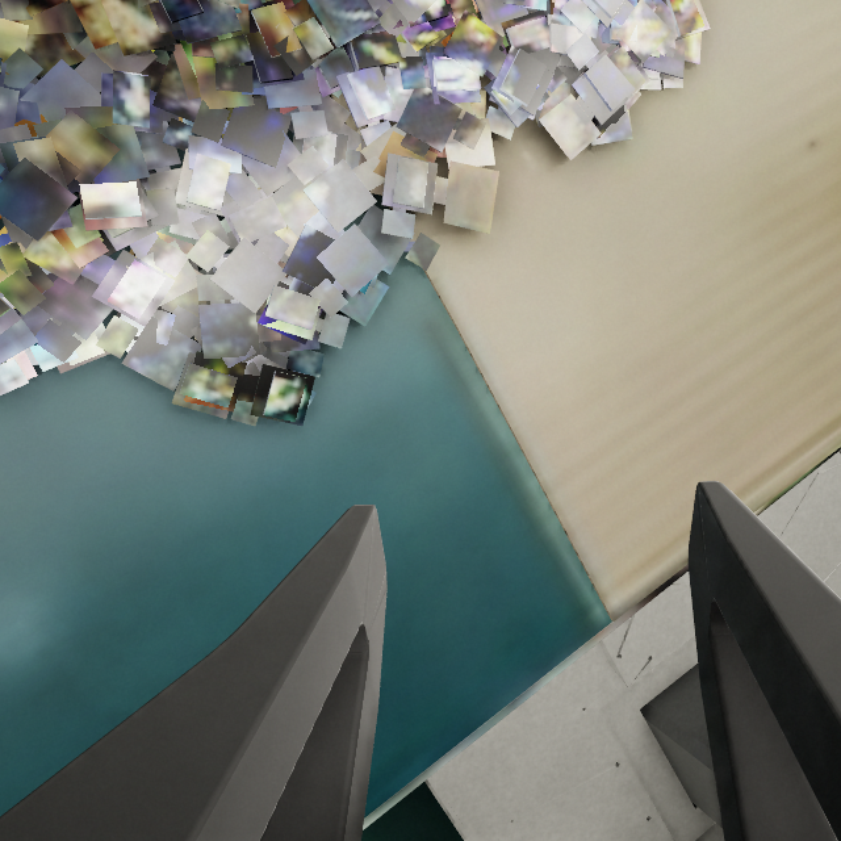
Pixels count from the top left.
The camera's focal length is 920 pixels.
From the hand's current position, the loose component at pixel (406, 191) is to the left.
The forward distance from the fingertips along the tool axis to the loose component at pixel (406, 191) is 0.117 m.
